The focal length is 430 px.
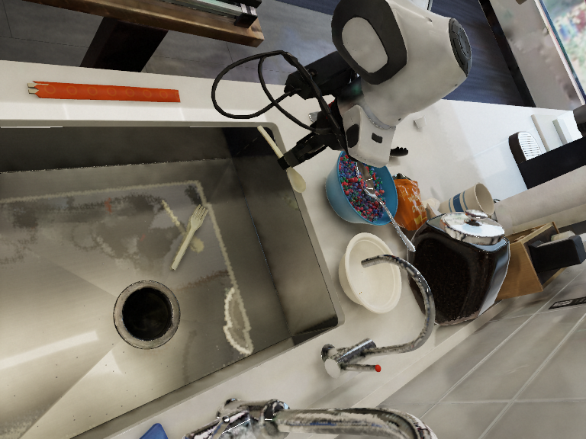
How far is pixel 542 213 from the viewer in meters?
1.186

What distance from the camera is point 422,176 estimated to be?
1.152m

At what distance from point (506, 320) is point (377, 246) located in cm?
30.4

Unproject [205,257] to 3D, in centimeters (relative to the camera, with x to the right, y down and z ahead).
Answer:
(-17.3, 7.5, 86.1)

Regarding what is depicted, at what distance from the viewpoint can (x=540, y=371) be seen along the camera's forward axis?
559 mm

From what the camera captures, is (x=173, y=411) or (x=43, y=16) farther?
(x=43, y=16)

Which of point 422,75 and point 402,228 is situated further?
point 402,228

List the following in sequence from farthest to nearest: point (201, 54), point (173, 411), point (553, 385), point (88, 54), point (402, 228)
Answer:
point (201, 54) > point (402, 228) > point (88, 54) > point (173, 411) > point (553, 385)

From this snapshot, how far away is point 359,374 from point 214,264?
0.346 meters

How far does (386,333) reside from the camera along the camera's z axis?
86.1 centimetres

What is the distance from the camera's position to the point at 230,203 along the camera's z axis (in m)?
0.938

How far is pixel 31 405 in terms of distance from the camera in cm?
60.8

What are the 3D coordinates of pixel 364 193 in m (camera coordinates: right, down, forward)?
(0.149, -0.054, 0.910)

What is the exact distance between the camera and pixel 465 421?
49.4 cm

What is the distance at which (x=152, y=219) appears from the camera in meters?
0.815

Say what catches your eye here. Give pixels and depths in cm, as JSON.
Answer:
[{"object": "metal spoon", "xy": [368, 177], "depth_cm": 91.1}, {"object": "cream spoon", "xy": [296, 181], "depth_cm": 79.2}, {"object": "blue bowl", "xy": [337, 197], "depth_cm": 84.1}]

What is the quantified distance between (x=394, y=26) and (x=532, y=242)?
0.686m

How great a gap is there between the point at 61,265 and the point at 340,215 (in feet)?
1.662
